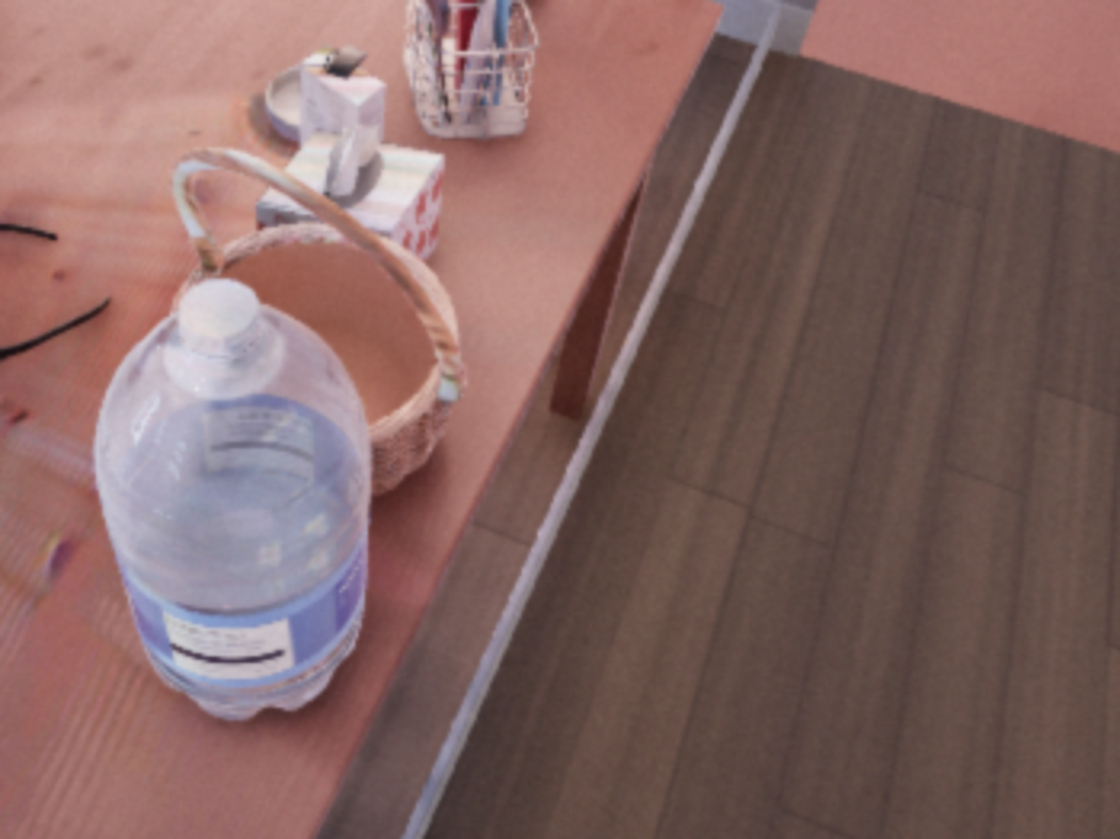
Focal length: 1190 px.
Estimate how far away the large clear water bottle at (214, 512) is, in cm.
63.1
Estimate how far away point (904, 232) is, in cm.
219.7
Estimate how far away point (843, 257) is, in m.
2.141
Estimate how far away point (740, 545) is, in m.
1.742
